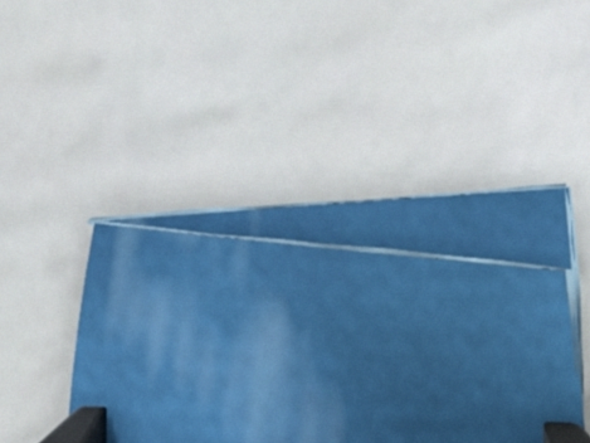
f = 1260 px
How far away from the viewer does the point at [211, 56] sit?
0.147 meters.

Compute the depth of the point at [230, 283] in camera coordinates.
0.132 meters.

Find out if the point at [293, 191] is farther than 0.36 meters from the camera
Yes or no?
No.

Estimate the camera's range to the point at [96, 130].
0.149 meters.

